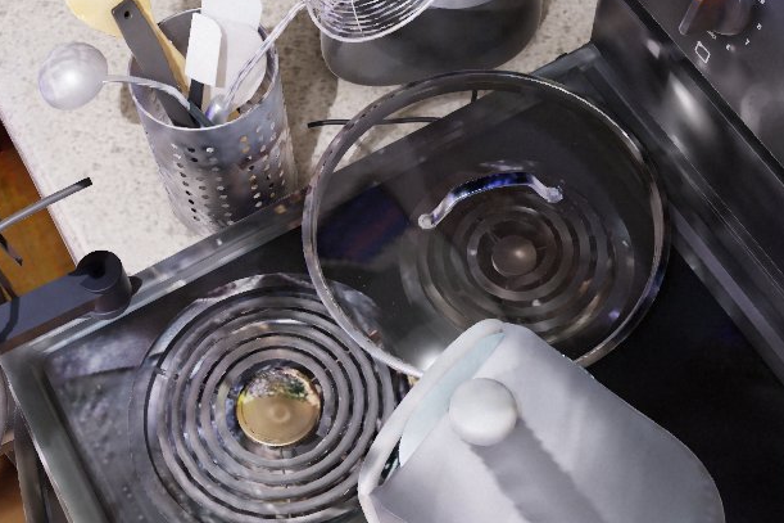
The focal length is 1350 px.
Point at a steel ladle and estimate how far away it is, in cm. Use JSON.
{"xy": [82, 70], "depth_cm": 102.6}
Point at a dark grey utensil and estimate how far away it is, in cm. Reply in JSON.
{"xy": [158, 63], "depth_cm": 106.8}
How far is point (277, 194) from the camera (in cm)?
115.5
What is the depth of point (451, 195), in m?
1.032
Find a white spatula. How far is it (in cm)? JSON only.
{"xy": [213, 7], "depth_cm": 105.6}
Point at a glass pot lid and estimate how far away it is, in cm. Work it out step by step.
Position in the image: (462, 229)
Edge pixels: (301, 232), (668, 210)
Size in the image = sqrt((668 - 301)^2 + (232 - 210)^2) = 368 px
True size: about 29.3 cm
Distance from the camera = focal length * true size / size in the image = 1350 * 29.3 / 368 = 107.5 cm
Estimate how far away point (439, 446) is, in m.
0.597
